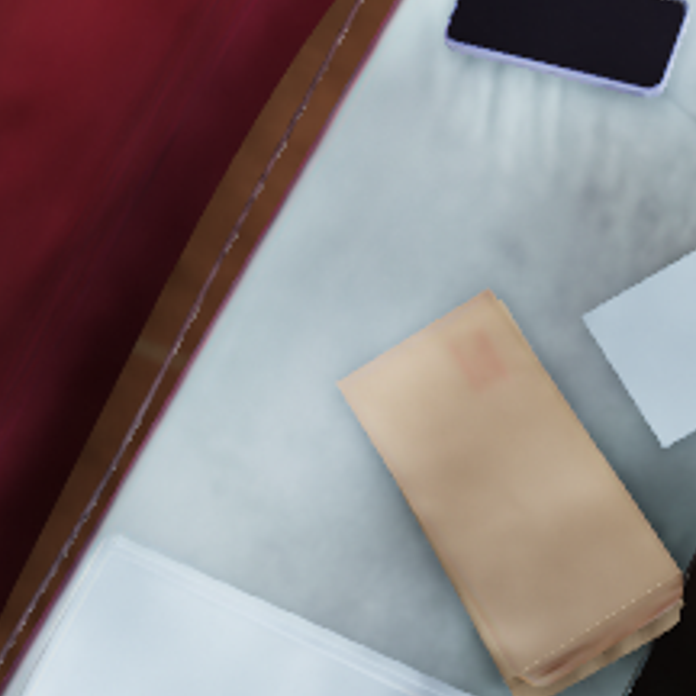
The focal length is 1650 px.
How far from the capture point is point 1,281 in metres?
1.401

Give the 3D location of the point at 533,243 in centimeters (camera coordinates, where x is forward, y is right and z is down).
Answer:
(110.9, 12.5, -7.1)

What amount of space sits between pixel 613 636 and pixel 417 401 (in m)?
0.203

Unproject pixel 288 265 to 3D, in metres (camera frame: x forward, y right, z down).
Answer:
(1.143, -0.040, -0.056)

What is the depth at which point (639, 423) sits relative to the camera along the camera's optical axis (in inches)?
41.28

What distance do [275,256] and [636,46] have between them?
0.939ft

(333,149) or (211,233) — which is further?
(211,233)

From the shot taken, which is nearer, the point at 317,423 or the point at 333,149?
the point at 317,423

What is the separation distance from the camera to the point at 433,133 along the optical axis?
3.787 feet

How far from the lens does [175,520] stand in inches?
43.12

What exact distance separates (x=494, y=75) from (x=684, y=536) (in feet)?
1.167

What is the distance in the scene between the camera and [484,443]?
1.059m

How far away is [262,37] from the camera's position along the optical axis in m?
1.649

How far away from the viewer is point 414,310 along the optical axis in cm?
111.1

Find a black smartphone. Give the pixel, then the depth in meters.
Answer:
[555,17], 1.150 meters

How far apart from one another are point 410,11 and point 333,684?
0.483 m

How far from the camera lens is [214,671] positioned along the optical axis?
1046 mm

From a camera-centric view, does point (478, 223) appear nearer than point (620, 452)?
No
